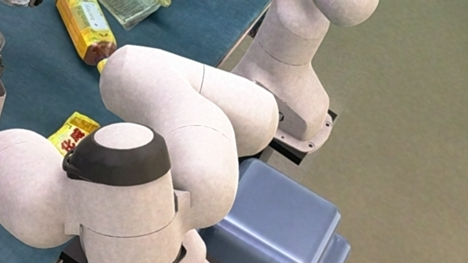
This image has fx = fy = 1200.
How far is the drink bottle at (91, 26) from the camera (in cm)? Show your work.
Real size ≈ 7.1 cm
Edges: (70, 36), (106, 20)
Size in pixels = √((106 − 70)² + (36 − 20)²) = 39 px
Depth = focal length × real size / size in pixels = 1200 × 7.1 / 39 = 218.5 cm
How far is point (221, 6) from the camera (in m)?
2.42
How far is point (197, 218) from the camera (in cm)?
144.6
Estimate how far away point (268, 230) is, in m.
2.04
